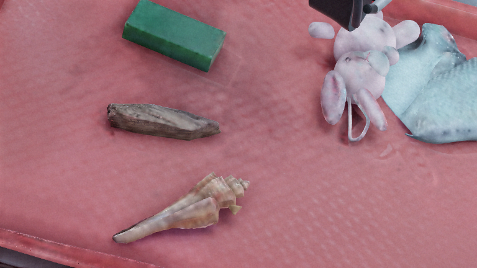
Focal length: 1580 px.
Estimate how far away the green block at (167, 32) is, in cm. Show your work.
Actual size ≈ 6.3 cm
Opposite edges: (129, 16), (218, 53)
Apparent size = √((218 − 129)² + (53 − 16)²) = 96 px
Distance = focal length × actual size ÷ apparent size = 1580 × 6.3 ÷ 96 = 103.7 cm
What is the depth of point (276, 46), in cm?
106.1
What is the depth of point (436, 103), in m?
1.031
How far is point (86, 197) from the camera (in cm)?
94.7
